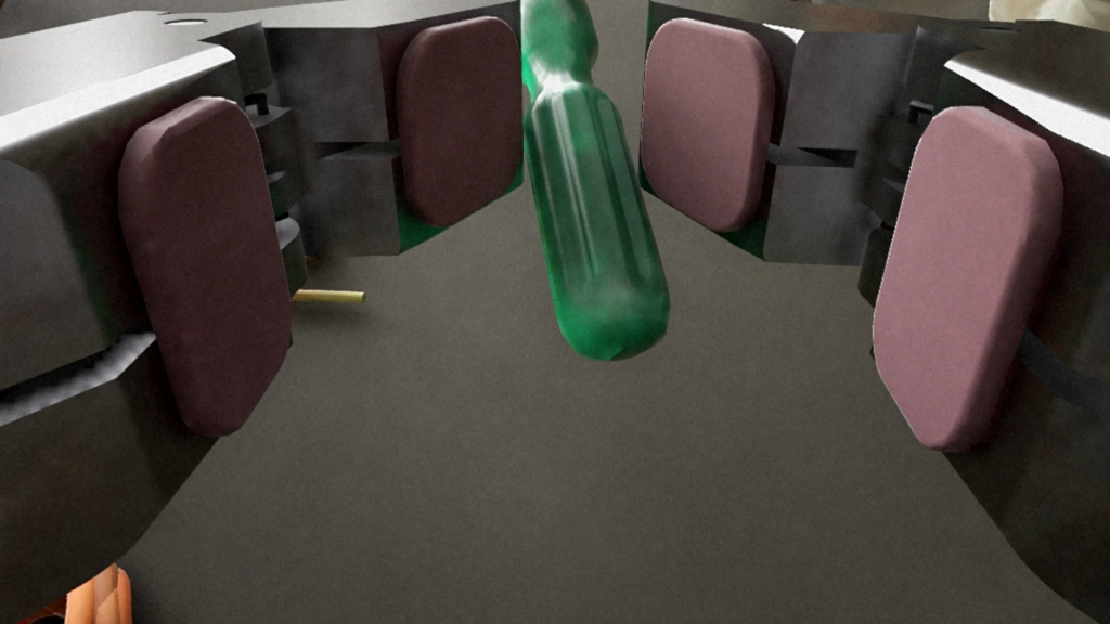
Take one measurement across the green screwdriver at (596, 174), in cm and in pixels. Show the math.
True size ≈ 1.9 cm
Endpoints: (532, 188), (635, 167)
Size in pixels = sqrt((635 - 532)^2 + (188 - 167)^2) = 105 px
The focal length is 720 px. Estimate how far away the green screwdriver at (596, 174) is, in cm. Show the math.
Depth = focal length * true size / size in pixels = 720 * 1.9 / 105 = 13.0 cm
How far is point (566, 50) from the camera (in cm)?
14.5
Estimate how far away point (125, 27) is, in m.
0.084
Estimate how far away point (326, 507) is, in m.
0.168
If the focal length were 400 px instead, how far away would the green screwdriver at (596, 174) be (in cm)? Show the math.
Depth = focal length * true size / size in pixels = 400 * 1.9 / 105 = 7.2 cm
